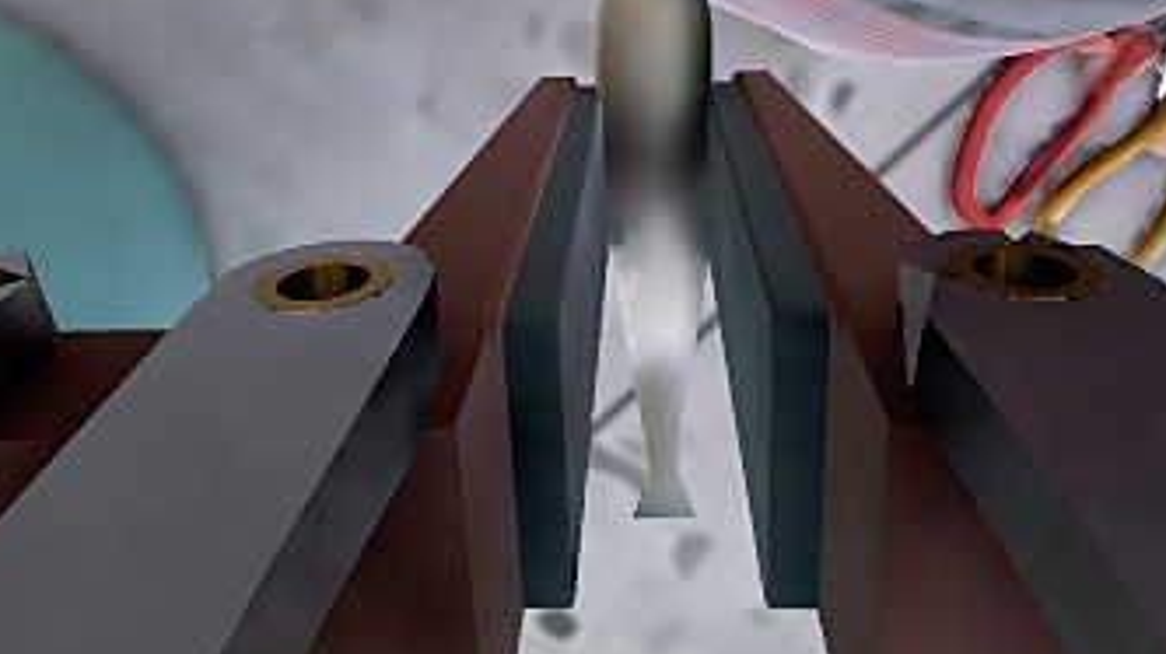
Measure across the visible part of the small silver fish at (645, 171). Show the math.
True size: about 1.1 cm
Opposite edges: (605, 171), (707, 171)
Apparent size = 707 - 605 = 102 px
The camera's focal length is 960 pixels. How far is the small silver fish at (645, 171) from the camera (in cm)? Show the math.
Distance = focal length * true size / apparent size = 960 * 1.1 / 102 = 10.4 cm
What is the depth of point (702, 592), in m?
0.44
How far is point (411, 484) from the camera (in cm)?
3.9
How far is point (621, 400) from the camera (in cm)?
41.9
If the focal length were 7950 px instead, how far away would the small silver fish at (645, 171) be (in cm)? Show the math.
Distance = focal length * true size / apparent size = 7950 * 1.1 / 102 = 85.7 cm
